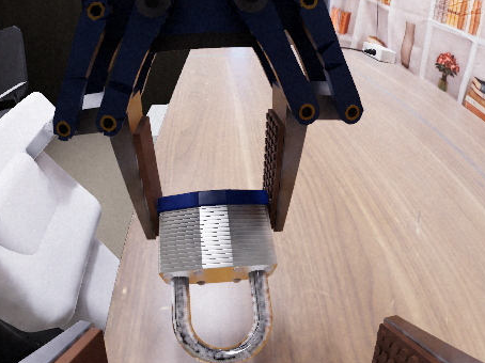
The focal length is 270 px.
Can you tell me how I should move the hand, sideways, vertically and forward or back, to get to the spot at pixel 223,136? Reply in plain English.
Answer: Looks like 0.7 cm to the left, 12.3 cm up and 26.9 cm forward.
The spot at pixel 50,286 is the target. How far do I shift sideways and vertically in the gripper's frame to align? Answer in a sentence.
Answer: The alignment correction needed for the spot at pixel 50,286 in gripper coordinates is 28.8 cm to the left and 10.6 cm down.
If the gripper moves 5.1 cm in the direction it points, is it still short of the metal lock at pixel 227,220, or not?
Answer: no
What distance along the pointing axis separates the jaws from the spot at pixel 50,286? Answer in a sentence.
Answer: I'd say 29.2 cm.
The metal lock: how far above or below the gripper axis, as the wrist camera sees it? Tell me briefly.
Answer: Looks like 3.6 cm up.
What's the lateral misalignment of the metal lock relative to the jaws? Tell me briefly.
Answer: Looks like 0.4 cm to the left.
